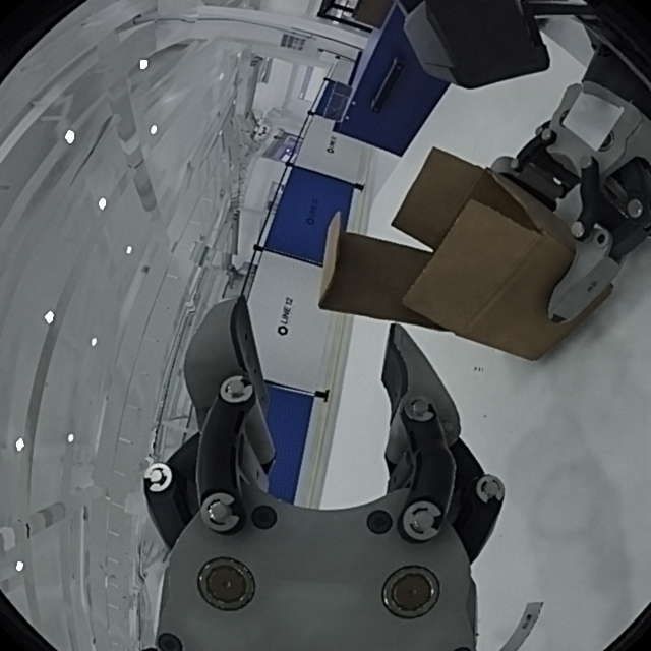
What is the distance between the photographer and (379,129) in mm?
626

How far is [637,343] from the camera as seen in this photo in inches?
4.03

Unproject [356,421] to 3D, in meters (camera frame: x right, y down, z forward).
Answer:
(0.051, 0.157, 0.480)

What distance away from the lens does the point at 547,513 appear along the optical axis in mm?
125

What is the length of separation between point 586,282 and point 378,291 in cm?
11.4

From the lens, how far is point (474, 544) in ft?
0.182

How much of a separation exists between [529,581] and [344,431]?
423 mm

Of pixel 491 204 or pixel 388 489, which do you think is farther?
pixel 491 204

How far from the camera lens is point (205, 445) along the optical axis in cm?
6.4

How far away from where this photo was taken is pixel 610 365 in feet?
0.386

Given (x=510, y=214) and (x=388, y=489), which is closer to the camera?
(x=388, y=489)

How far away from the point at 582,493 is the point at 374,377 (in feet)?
1.175

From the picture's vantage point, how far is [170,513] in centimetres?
6.1

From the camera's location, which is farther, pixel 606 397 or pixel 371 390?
pixel 371 390

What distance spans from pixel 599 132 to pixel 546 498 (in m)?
0.204

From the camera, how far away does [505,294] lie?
13.5 cm

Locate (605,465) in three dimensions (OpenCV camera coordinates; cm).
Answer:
(15.0, 7.5, 10.1)
